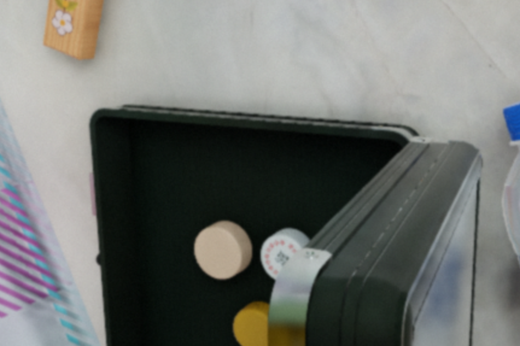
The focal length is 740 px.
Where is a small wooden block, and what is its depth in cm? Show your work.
Position in the image: (81, 31)
Endpoints: (48, 2), (102, 10)
Size in the image = sqrt((102 - 48)^2 + (10 - 2)^2) = 55 px
Real size ≈ 3.3 cm
Depth = focal length * real size / size in the image = 740 * 3.3 / 55 = 44.4 cm
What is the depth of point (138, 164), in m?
0.477
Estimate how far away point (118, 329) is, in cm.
48.3
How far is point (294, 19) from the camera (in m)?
0.419
